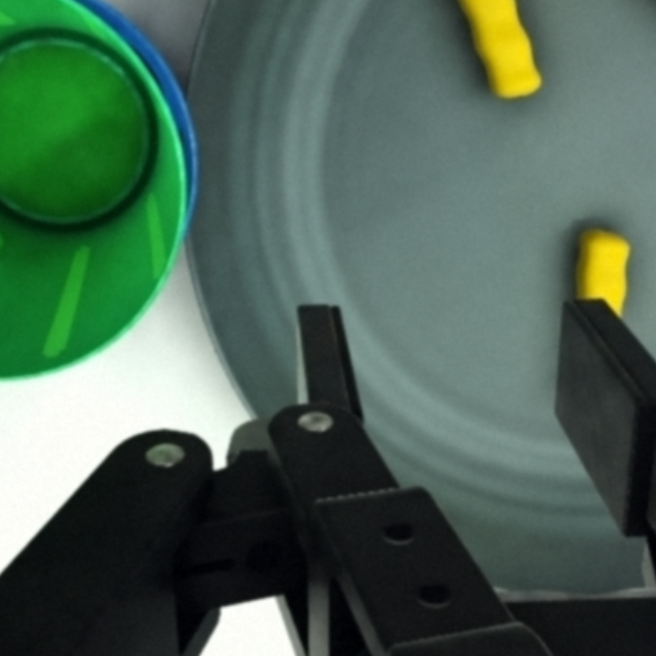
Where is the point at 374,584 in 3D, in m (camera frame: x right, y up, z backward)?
(0.004, -0.023, -0.089)

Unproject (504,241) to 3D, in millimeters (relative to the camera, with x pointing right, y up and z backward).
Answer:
(51, 25, -296)

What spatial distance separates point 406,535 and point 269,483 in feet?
0.10

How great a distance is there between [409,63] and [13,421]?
162mm

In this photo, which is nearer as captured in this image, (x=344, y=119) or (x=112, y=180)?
(x=112, y=180)

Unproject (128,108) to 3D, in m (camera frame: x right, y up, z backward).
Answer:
(-0.052, 0.057, -0.256)

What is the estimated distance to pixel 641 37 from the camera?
280 millimetres

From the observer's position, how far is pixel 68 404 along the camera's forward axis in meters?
0.31

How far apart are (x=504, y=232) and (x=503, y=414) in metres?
0.06

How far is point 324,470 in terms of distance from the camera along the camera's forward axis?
11.5 centimetres

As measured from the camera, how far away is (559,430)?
1.040 ft

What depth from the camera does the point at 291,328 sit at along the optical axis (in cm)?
29.3

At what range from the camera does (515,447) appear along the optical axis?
1.039 ft

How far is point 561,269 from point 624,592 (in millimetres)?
207

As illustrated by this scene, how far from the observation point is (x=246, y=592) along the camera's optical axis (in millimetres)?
123

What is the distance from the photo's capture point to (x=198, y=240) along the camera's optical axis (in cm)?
26.1

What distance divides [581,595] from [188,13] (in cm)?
21.8

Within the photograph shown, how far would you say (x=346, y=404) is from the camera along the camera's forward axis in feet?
0.44

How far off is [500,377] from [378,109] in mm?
89
